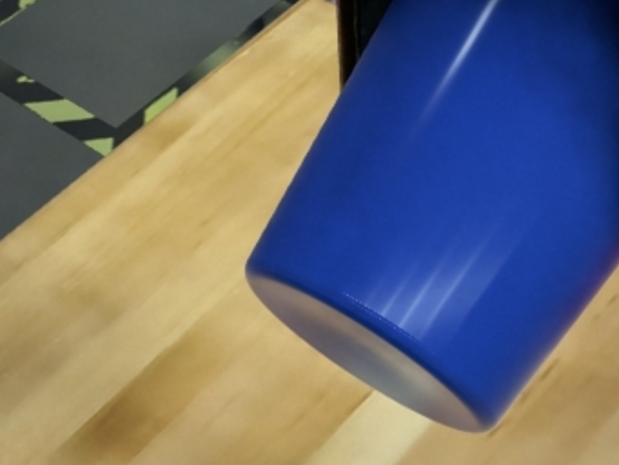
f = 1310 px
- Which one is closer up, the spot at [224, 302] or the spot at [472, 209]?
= spot at [472, 209]
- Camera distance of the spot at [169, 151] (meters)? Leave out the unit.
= 0.590
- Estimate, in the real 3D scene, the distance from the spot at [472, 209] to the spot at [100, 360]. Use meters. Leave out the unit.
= 0.294
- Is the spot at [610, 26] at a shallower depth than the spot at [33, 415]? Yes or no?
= Yes
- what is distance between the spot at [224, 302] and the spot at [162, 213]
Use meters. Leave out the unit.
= 0.058
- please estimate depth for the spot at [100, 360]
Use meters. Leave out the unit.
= 0.518
